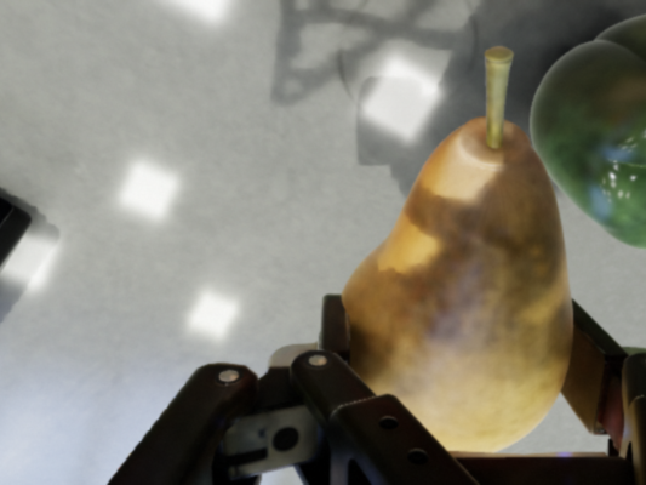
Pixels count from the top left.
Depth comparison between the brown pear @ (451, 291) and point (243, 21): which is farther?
Point (243, 21) is further away.
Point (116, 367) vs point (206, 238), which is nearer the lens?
Pretty sure it's point (206, 238).
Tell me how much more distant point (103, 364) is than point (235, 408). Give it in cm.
My estimate is 25.1 cm.
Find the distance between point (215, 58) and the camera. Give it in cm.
That's 23.9 cm.
